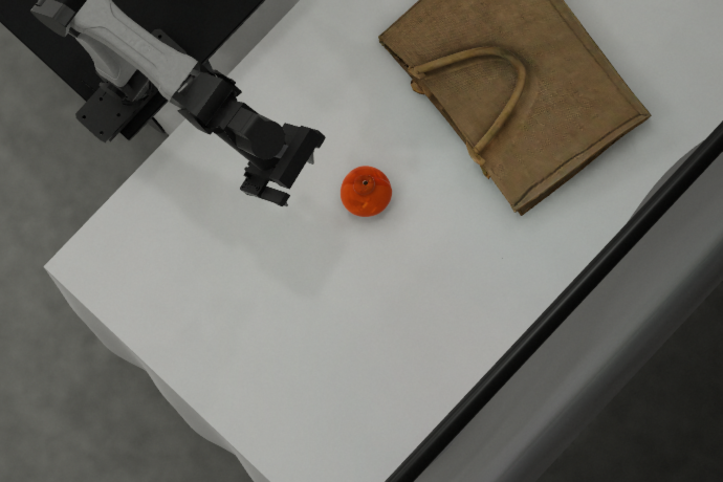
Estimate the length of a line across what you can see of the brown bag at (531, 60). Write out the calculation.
Actual size ≈ 26.8 cm
Edges: (449, 124), (580, 23)
Size in the image = √((580 - 449)² + (124 - 23)²) = 165 px
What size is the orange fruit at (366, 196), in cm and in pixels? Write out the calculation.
Actual size ≈ 8.3 cm
Edges: (366, 165), (366, 216)
Size in the image = 216 - 165 = 51 px
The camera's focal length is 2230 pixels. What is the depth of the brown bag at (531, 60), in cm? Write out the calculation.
Distance = focal length · actual size / size in the image = 2230 · 26.8 / 165 = 362.2 cm
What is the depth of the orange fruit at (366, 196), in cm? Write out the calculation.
Distance = focal length · actual size / size in the image = 2230 · 8.3 / 51 = 362.9 cm
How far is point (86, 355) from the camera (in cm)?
441.0
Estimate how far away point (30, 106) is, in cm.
451.4
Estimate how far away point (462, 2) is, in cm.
365.4
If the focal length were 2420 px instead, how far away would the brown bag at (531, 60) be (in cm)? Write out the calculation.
Distance = focal length · actual size / size in the image = 2420 · 26.8 / 165 = 393.1 cm
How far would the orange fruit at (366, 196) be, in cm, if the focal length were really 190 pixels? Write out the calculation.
Distance = focal length · actual size / size in the image = 190 · 8.3 / 51 = 30.9 cm
